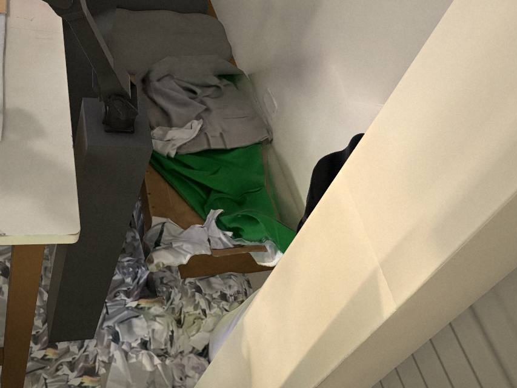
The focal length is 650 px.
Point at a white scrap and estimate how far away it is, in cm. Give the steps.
Location: (171, 247)
Endpoints: (148, 246), (207, 234)
Span in pixels = sqrt((207 - 148)^2 + (246 - 234)^2) = 60 px
Actual span ≈ 20.0 cm
Distance from the camera = focal length * actual span / span in pixels = 650 * 20.0 / 60 = 216.7 cm
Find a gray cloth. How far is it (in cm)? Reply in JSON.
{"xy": [211, 98], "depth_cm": 255.4}
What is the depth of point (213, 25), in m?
2.867
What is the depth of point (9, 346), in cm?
169.7
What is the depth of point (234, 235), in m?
2.221
